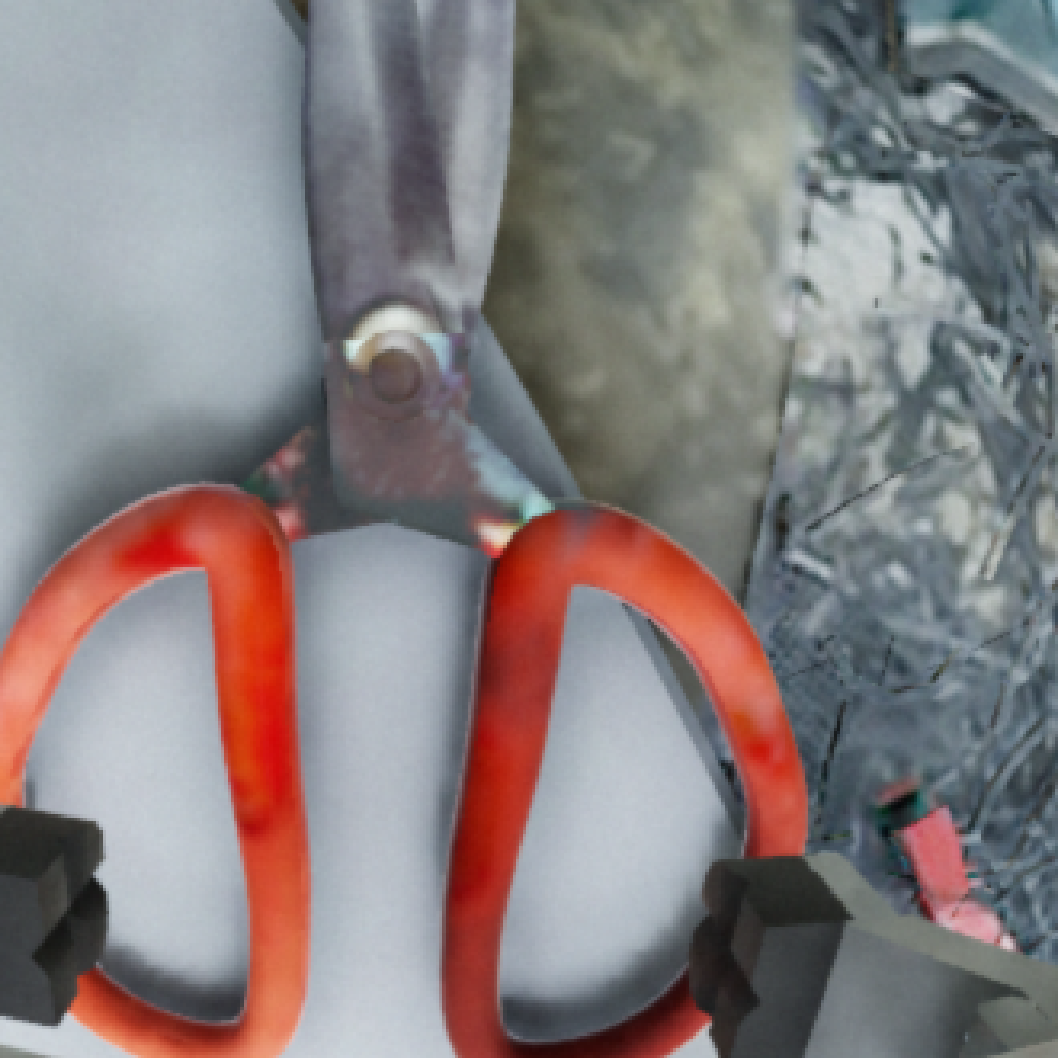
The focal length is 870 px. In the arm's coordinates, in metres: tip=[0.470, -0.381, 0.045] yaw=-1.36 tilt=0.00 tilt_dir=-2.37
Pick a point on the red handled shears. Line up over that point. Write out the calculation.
Red handled shears: pixel (421, 242)
Going straight down, the gripper lands at: (410, 746)
Gap right in the picture: about -0.002 m
Gap up in the picture: about 0.076 m
Picture right, in the arm's axes = (cos(yaw), sin(yaw)) = (cos(-1.36), sin(-1.36)) = (0.209, -0.978)
Picture up, in the arm's axes = (-sin(yaw), cos(yaw)) = (0.978, 0.209)
Move = gap right * picture right + gap up * picture up = -0.002 * (0.209, -0.978) + 0.076 * (0.978, 0.209) = (0.074, 0.018) m
Goal = tip + move = (0.470, -0.381) + (0.074, 0.018) = (0.544, -0.363) m
Length of the move = sqrt(0.074^2 + 0.018^2) = 0.076 m
Lined up before moving (within 0.02 m)? 0.076 >= 0.02, so no
